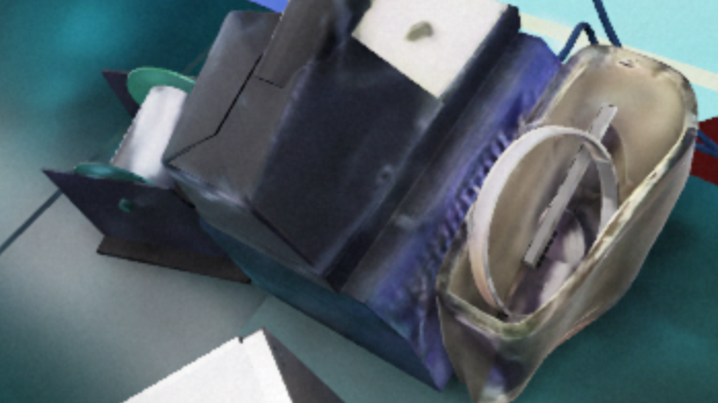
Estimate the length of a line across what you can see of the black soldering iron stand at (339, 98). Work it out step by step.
Physical size ~ 9.7 cm
Edges: (224, 19), (429, 161)
Size in pixels = sqrt((429 - 224)**2 + (161 - 19)**2) = 249 px
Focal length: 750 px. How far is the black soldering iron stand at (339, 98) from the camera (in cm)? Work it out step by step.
Distance from the camera = focal length * physical size / size in pixels = 750 * 9.7 / 249 = 29.2 cm
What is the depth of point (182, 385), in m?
0.181
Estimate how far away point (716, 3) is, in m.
1.350
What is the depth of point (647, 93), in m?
0.334
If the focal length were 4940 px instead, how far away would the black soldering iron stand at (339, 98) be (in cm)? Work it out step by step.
Distance from the camera = focal length * physical size / size in pixels = 4940 * 9.7 / 249 = 192.4 cm
